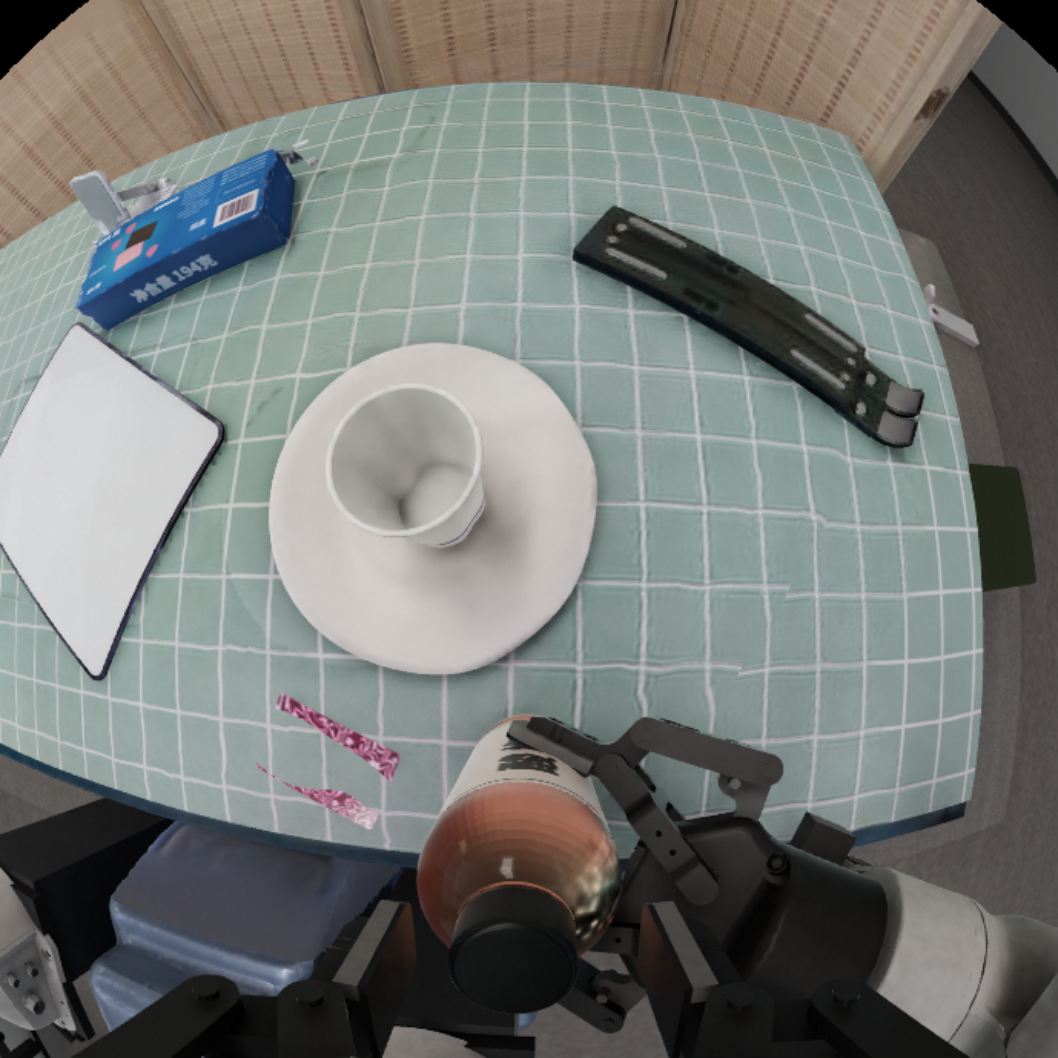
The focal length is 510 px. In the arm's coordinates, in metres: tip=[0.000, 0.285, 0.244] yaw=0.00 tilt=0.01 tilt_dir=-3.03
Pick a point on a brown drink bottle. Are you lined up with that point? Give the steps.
Brown drink bottle: pixel (486, 829)
Going straight down, the gripper lands at: (532, 760)
Error right in the picture ≈ -0.011 m
Error up in the picture ≈ 0.022 m, after correcting for the viewing angle (in raw pixels, the point is below the landing spot)
Picture right, in the arm's axes = (cos(yaw), sin(yaw)) = (cos(0.00), sin(0.00)) = (1.000, 0.000)
Picture up, in the arm's axes = (-sin(yaw), cos(yaw)) = (0.000, 1.000)
Move = error right × picture right + error up × picture up = -0.011 × (1.000, 0.000) + 0.022 × (0.000, 1.000) = (-0.011, 0.022) m
New position = tip + move = (0.000, 0.285) + (-0.011, 0.022) = (-0.011, 0.307) m
Distance to move = √((-0.011)² + 0.022²) = 0.025 m
Lined up (within 0.02 m)? 0.025 ≥ 0.02, so no
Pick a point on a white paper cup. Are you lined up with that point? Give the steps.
White paper cup: pixel (410, 466)
Going straight down, the gripper lands at: (532, 760)
Error right in the picture ≈ -0.067 m
Error up in the picture ≈ 0.167 m
Picture right, in the arm's axes = (cos(yaw), sin(yaw)) = (cos(0.00), sin(0.00)) = (1.000, 0.000)
Picture up, in the arm's axes = (-sin(yaw), cos(yaw)) = (0.000, 1.000)
Move = error right × picture right + error up × picture up = -0.067 × (1.000, 0.000) + 0.167 × (0.000, 1.000) = (-0.067, 0.167) m
New position = tip + move = (0.000, 0.285) + (-0.067, 0.167) = (-0.067, 0.452) m
Distance to move = √((-0.067)² + 0.167²) = 0.180 m
Lined up (within 0.02 m)? 0.180 ≥ 0.02, so no
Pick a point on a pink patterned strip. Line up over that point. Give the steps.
Pink patterned strip: pixel (332, 728)
Going straight down, the gripper lands at: (532, 760)
Error right in the picture ≈ -0.120 m
Error up in the picture ≈ 0.015 m
Picture right, in the arm's axes = (cos(yaw), sin(yaw)) = (cos(0.00), sin(0.00)) = (1.000, 0.000)
Picture up, in the arm's axes = (-sin(yaw), cos(yaw)) = (0.000, 1.000)
Move = error right × picture right + error up × picture up = -0.120 × (1.000, 0.000) + 0.015 × (0.000, 1.000) = (-0.120, 0.015) m
New position = tip + move = (0.000, 0.285) + (-0.120, 0.015) = (-0.120, 0.300) m
Distance to move = √((-0.120)² + 0.015²) = 0.121 m
Lined up to begin with (within 0.02 m)? 0.121 ≥ 0.02, so no
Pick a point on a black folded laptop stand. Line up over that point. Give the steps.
Black folded laptop stand: pixel (860, 387)
Going straight down, the gripper lands at: (532, 760)
Error right in the picture ≈ 0.234 m
Error up in the picture ≈ 0.240 m
Picture right, in the arm's axes = (cos(yaw), sin(yaw)) = (cos(0.00), sin(0.00)) = (1.000, 0.000)
Picture up, in the arm's axes = (-sin(yaw), cos(yaw)) = (0.000, 1.000)
Move = error right × picture right + error up × picture up = 0.234 × (1.000, 0.000) + 0.240 × (0.000, 1.000) = (0.234, 0.240) m
New position = tip + move = (0.000, 0.285) + (0.234, 0.240) = (0.234, 0.525) m
Distance to move = √(0.234² + 0.240²) = 0.335 m
Lined up to begin with (within 0.02 m)? 0.335 ≥ 0.02, so no
